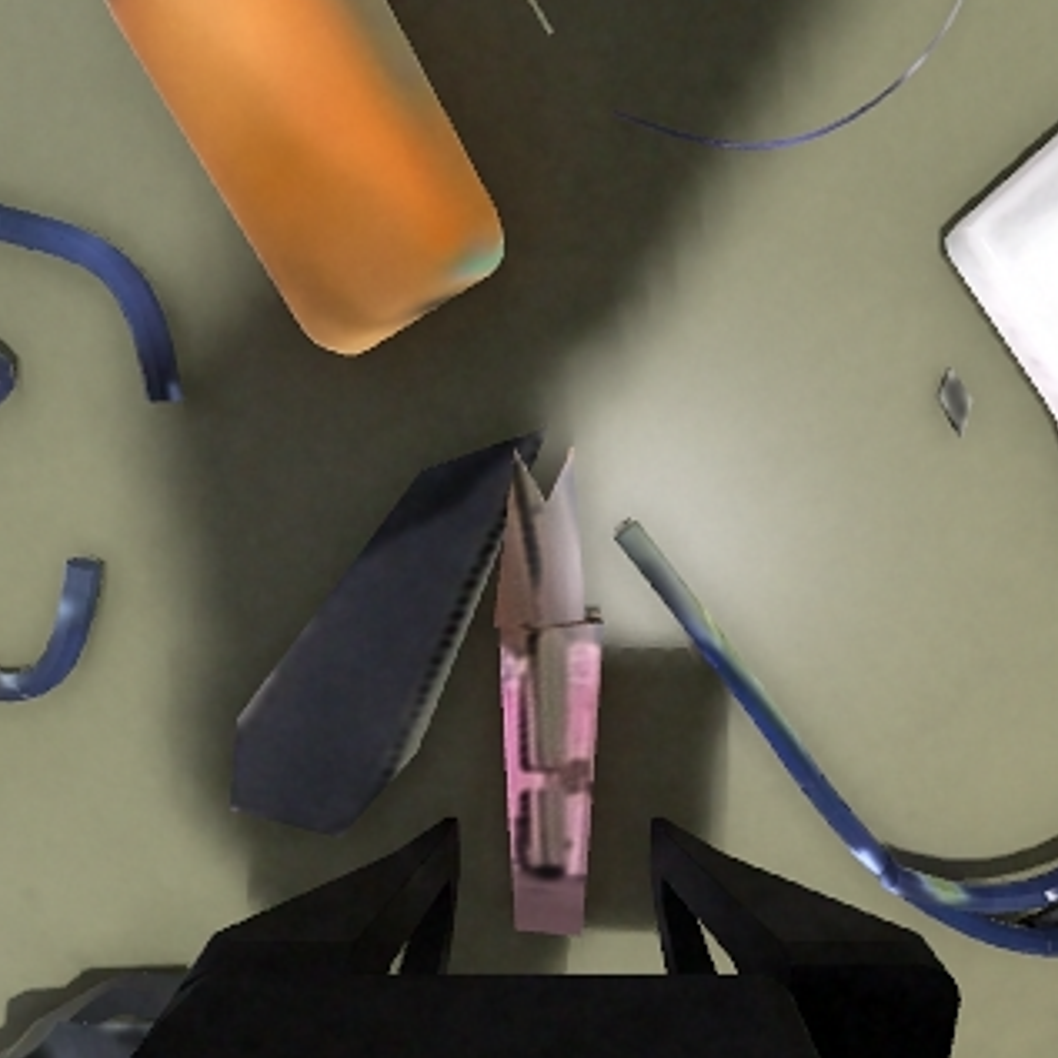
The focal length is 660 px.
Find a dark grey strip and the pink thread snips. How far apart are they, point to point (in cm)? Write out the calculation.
Dark grey strip: pixel (335, 669), depth: about 14.8 cm
Pink thread snips: pixel (535, 689), depth: about 14.3 cm
Difference in the image plane: about 4.5 cm
Depth difference = 14.8 - 14.3 = 0.5 cm
Total distance = sqrt(difference in the image plane^2 + depth difference^2) = sqrt(4.5^2 + 0.5^2) = 4.5 cm
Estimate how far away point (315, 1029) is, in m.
0.070
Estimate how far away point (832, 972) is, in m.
0.076
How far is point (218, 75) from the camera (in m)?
0.104
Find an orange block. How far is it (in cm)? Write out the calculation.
Location: (355, 168)
Opposite edges: (208, 173), (411, 50)
Apparent span = sqrt((411 - 208)^2 + (173 - 50)^2) = 237 px
True span: about 3.8 cm
Depth = focal length * true span / apparent span = 660 * 3.8 / 237 = 10.6 cm
